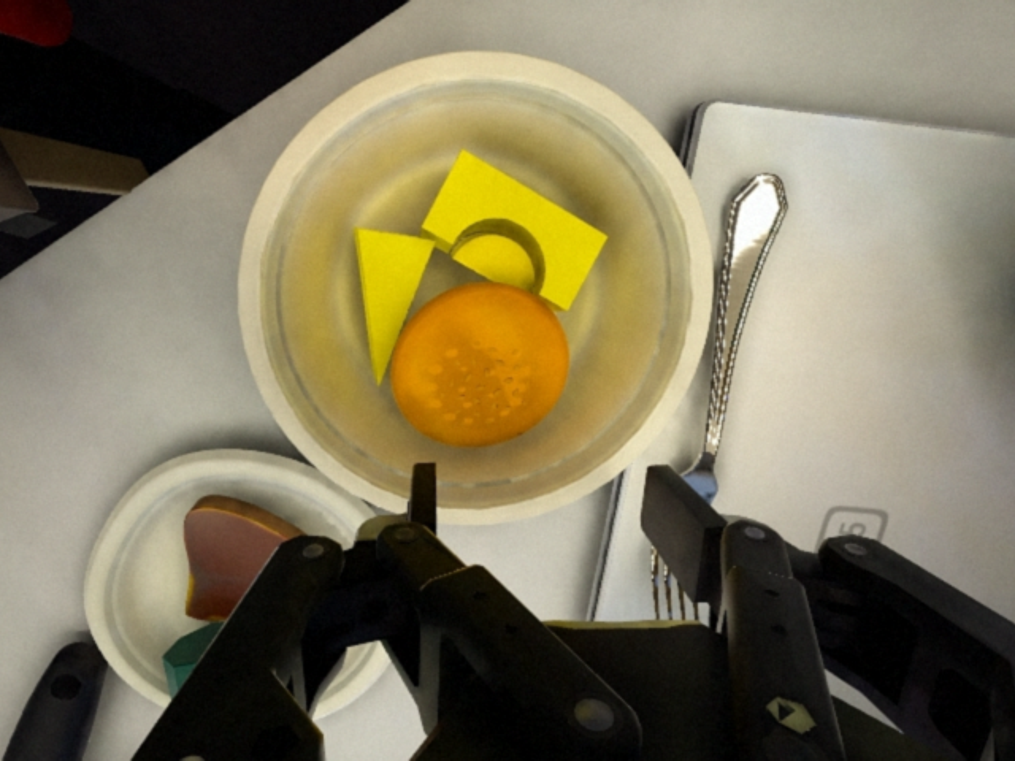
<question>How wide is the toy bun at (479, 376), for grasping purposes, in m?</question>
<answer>Close to 0.067 m.</answer>
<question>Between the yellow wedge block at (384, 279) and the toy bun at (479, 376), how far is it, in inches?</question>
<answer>My estimate is 1.9 in.</answer>
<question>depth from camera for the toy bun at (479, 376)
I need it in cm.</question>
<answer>About 20.1 cm.</answer>
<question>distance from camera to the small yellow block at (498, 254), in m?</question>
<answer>Estimated at 0.203 m.</answer>
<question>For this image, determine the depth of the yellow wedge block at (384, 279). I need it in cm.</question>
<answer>The yellow wedge block at (384, 279) sits about 20.0 cm away.</answer>
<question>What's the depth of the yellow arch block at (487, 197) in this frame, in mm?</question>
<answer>193 mm, roughly.</answer>
